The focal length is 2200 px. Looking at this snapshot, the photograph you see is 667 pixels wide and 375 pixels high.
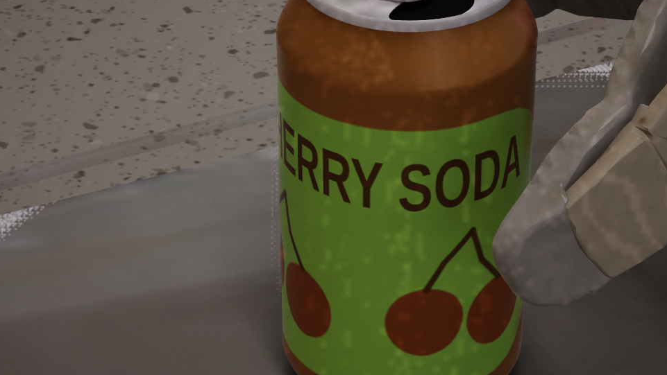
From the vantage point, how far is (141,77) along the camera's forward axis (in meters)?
2.489

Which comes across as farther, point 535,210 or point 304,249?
point 304,249

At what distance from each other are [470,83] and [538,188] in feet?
0.114

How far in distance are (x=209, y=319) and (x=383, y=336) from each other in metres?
0.080

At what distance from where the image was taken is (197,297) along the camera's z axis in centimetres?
63.9

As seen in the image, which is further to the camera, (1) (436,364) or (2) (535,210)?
(1) (436,364)

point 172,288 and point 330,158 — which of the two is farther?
point 172,288

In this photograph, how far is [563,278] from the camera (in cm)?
51.5

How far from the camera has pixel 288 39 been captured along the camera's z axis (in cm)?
54.2

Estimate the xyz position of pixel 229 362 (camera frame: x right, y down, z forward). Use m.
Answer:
(-0.029, 0.049, 0.612)

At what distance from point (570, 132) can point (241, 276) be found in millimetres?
162

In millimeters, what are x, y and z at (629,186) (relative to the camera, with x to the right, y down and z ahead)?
(68, 0, 508)

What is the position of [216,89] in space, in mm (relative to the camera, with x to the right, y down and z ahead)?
(-131, -109, 2466)

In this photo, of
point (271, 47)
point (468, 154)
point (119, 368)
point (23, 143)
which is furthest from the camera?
point (271, 47)

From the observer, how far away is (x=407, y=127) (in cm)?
53.1

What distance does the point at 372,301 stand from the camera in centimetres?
56.0

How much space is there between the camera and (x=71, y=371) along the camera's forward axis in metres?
0.609

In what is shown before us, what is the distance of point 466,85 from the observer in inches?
20.80

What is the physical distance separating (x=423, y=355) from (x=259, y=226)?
0.116m

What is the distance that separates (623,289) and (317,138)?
0.455ft

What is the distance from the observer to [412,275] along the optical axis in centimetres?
55.4

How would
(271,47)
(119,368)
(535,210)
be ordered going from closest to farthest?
1. (535,210)
2. (119,368)
3. (271,47)
